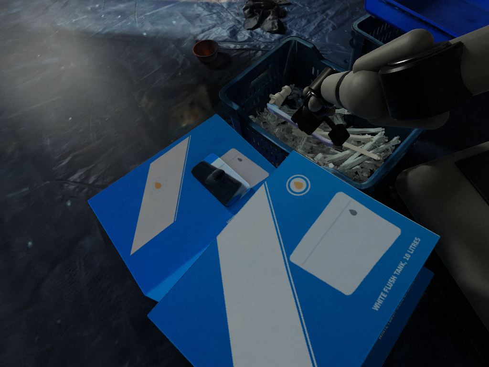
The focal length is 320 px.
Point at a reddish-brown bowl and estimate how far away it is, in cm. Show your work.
Position in the image: (205, 53)
Opposite edges: (192, 50), (217, 50)
Size in the image = 217 − 192 = 25 px
True size ≈ 11.0 cm
Depth = focal length × true size / size in the image = 320 × 11.0 / 25 = 140.8 cm
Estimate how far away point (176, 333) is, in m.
0.58
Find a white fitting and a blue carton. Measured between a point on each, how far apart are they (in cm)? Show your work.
White fitting: at (275, 99), depth ≈ 94.2 cm
Blue carton: at (312, 260), depth ≈ 62.4 cm
Offset across the image ≈ 40.5 cm
Depth offset = 94.2 − 62.4 = 31.8 cm
Straight-line distance = √(offset across the image² + depth offset²) = √(40.5² + 31.8²) = 51.5 cm
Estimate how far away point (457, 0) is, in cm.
104.7
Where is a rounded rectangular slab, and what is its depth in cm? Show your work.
Position in the image: (220, 177)
Opposite edges: (209, 191), (231, 168)
Size in the image = √((231 − 209)² + (191 − 168)²) = 32 px
True size ≈ 9.2 cm
Depth = focal length × true size / size in the image = 320 × 9.2 / 32 = 92.0 cm
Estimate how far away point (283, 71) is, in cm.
107.5
